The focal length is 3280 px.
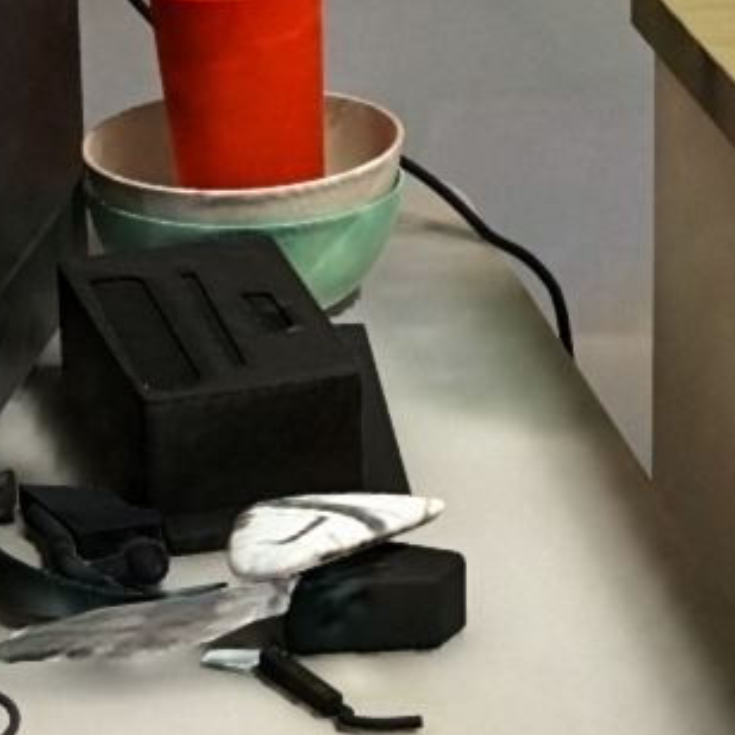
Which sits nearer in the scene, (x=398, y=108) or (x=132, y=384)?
(x=132, y=384)

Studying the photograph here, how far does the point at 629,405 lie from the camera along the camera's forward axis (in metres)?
1.874

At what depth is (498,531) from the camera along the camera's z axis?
1.298 meters

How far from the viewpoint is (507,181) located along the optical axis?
71.45 inches

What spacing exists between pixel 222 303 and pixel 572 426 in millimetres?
159

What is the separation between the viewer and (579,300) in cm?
184.7

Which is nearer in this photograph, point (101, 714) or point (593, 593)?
point (101, 714)

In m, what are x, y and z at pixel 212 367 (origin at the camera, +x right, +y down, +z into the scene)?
(-0.061, 0.000, 1.304)

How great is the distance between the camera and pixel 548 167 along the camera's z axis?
181.6 centimetres

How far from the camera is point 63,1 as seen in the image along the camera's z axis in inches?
56.15

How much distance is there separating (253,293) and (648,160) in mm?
488

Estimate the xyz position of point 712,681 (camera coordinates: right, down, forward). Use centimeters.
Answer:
(12.3, 11.1, 117.2)

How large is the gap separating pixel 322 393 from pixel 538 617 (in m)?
0.137

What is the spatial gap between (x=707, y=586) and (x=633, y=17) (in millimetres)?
302

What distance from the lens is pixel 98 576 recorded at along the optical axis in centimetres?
123.3

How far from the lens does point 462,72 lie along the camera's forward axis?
178.8cm

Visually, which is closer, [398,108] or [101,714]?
[101,714]
